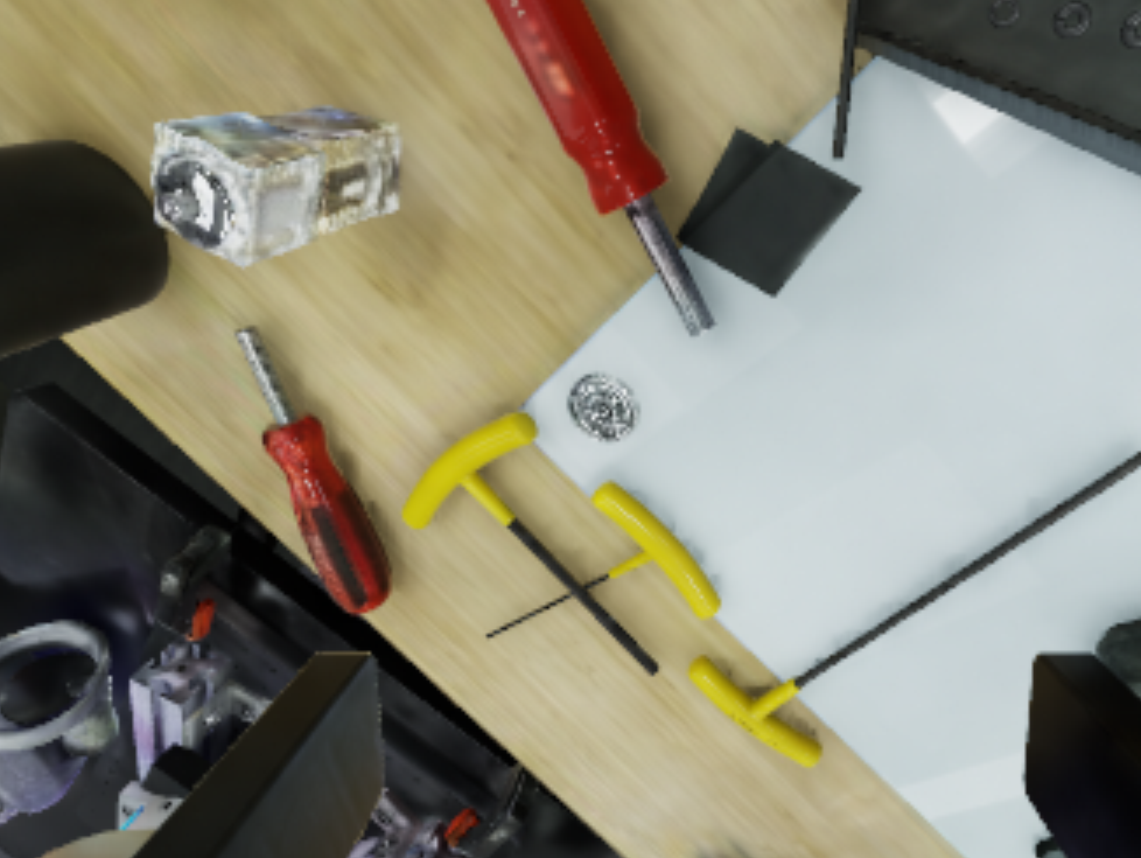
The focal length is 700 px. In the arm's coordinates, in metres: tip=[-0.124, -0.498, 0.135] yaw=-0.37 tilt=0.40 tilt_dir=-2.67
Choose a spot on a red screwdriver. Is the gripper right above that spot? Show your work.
Red screwdriver: pixel (544, 22)
Spot straight below the gripper: (812, 297)
Error right in the picture ~ -0.088 m
Error up in the picture ~ 0.089 m
Picture right, in the arm's axes = (cos(yaw), sin(yaw)) = (cos(-0.37), sin(-0.37)) = (0.932, -0.362)
Picture up, in the arm's axes = (-sin(yaw), cos(yaw)) = (0.362, 0.932)
Move = error right * picture right + error up * picture up = -0.088 * (0.932, -0.362) + 0.089 * (0.362, 0.932) = (-0.050, 0.115) m
New position = tip + move = (-0.124, -0.498) + (-0.050, 0.115) = (-0.174, -0.383) m
Distance to move = sqrt((-0.050)**2 + 0.115**2) = 0.125 m
Lined up (within 0.02 m)? 0.125 >= 0.02, so no
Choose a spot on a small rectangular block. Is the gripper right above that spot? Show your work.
Small rectangular block: pixel (330, 152)
Spot straight below the gripper: (812, 297)
Error right in the picture ~ -0.167 m
Error up in the picture ~ 0.049 m
Picture right, in the arm's axes = (cos(yaw), sin(yaw)) = (cos(-0.37), sin(-0.37)) = (0.932, -0.362)
Picture up, in the arm's axes = (-sin(yaw), cos(yaw)) = (0.362, 0.932)
Move = error right * picture right + error up * picture up = -0.167 * (0.932, -0.362) + 0.049 * (0.362, 0.932) = (-0.138, 0.106) m
New position = tip + move = (-0.124, -0.498) + (-0.138, 0.106) = (-0.262, -0.392) m
Distance to move = sqrt((-0.138)**2 + 0.106**2) = 0.174 m
Lined up (within 0.02 m)? 0.174 >= 0.02, so no
